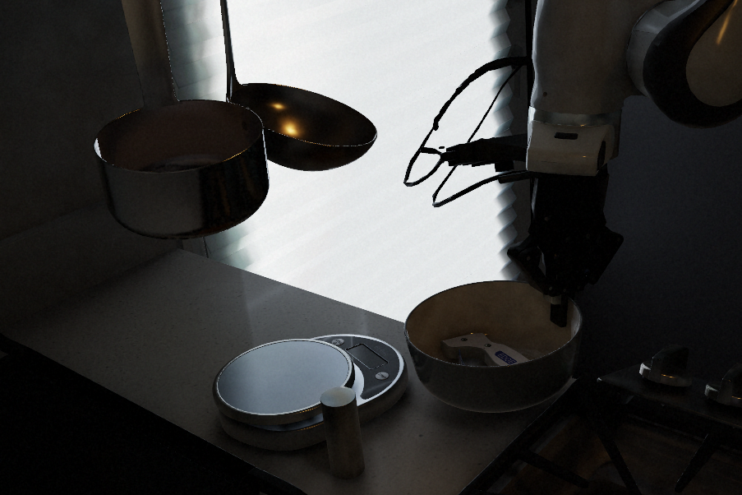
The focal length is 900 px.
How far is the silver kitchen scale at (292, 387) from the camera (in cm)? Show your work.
Physical size ≈ 19.6 cm
Opposite edges: (218, 408), (407, 371)
Size in the image = sqrt((407 - 218)^2 + (408 - 371)^2) = 193 px
Distance = focal length * physical size / size in the image = 900 * 19.6 / 193 = 91.4 cm
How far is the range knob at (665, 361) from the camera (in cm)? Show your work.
Physical size ≈ 4.3 cm
Opposite edges: (665, 344), (665, 387)
Size in the image = 387 - 344 = 43 px
Distance = focal length * physical size / size in the image = 900 * 4.3 / 43 = 90.0 cm
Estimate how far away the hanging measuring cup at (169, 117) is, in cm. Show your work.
Physical size ≈ 6.5 cm
Opposite edges: (104, 126), (248, 107)
Size in the image = sqrt((248 - 104)^2 + (126 - 107)^2) = 145 px
Distance = focal length * physical size / size in the image = 900 * 6.5 / 145 = 40.3 cm
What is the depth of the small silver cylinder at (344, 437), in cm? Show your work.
Physical size ≈ 8.7 cm
Opposite edges: (337, 386), (351, 479)
Size in the image = sqrt((351 - 337)^2 + (479 - 386)^2) = 94 px
Distance = focal length * physical size / size in the image = 900 * 8.7 / 94 = 83.3 cm
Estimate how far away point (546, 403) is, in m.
0.912
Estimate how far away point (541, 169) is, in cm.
80.6
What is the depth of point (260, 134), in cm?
39.8
